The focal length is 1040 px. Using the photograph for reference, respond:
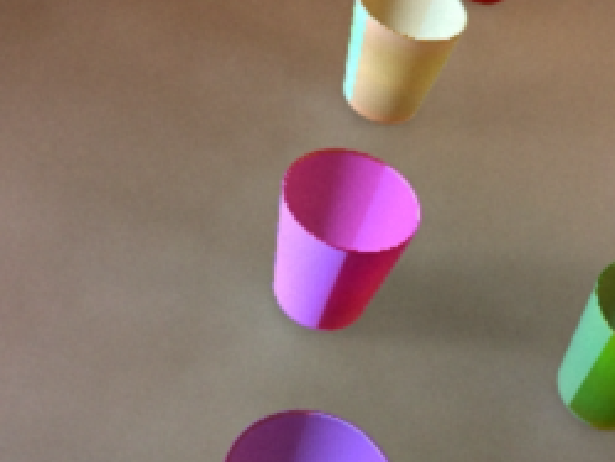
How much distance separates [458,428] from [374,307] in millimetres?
91

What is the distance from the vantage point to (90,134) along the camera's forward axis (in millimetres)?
661

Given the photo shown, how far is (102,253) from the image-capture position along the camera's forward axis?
1.966ft

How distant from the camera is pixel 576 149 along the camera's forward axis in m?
0.76

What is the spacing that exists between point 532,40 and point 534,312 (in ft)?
0.96

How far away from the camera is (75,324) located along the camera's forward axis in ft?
1.84

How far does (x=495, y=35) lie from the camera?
0.84 meters

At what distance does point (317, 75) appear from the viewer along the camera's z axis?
0.75 m

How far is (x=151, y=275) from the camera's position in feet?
1.96

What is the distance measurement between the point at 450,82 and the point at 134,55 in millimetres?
230

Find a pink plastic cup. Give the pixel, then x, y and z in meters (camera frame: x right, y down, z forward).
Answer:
[339, 218], at (0.019, -0.007, 0.605)

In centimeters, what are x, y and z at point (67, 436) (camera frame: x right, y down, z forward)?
(-11.7, 10.1, 51.6)

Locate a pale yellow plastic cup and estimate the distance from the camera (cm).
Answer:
[401,3], 72.6 cm

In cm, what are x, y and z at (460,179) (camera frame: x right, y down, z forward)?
(10.5, -3.6, 71.0)

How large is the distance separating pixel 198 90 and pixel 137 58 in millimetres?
47

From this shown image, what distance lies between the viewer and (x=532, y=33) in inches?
33.54

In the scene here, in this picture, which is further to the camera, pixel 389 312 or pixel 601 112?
pixel 601 112
